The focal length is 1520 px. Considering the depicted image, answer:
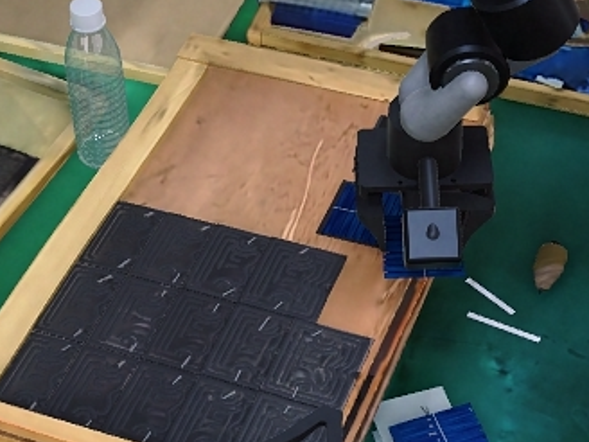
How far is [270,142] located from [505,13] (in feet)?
1.389

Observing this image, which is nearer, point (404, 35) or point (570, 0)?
point (570, 0)

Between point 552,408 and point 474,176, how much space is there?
0.229m

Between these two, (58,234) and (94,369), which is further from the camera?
(58,234)

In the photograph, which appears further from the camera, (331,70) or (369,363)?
(331,70)

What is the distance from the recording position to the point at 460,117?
3.558 feet

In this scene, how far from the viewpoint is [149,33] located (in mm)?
1584

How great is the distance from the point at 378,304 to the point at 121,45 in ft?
1.547

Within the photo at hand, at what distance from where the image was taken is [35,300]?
1273 mm

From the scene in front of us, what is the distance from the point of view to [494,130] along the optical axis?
4.844 feet

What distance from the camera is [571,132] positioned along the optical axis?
1474 millimetres

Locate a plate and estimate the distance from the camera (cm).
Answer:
[92, 288], 128.6 cm

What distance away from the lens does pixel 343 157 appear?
138.4cm

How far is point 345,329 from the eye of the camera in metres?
1.239

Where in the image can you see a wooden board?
(182,151)

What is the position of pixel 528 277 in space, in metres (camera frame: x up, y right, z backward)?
(-0.050, 0.209, -1.345)

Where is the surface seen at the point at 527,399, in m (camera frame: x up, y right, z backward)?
(-0.148, 0.193, -1.254)

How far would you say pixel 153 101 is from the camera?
1.442 m

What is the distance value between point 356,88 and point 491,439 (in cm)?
38.7
